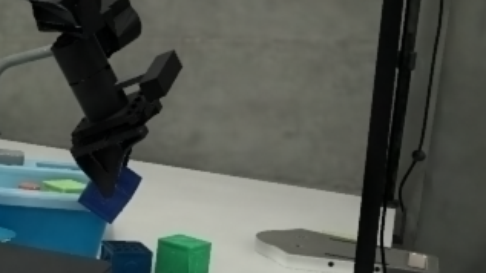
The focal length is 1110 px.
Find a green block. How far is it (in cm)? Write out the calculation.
Pixel: (175, 253)
Endpoints: (156, 256), (209, 263)
Size in the image = √((209 − 156)² + (263 − 256)²) = 53 px
Real size ≈ 7.4 cm
Depth = focal length × real size ÷ size in the image = 1110 × 7.4 ÷ 53 = 155.0 cm
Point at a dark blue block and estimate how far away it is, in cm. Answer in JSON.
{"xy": [132, 264], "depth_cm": 142.6}
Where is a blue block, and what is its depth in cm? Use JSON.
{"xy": [128, 181], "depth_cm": 142.2}
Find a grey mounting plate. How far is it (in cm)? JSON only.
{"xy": [316, 247], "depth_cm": 170.7}
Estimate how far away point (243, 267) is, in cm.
161.9
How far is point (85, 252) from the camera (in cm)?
153.1
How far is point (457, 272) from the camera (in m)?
2.289
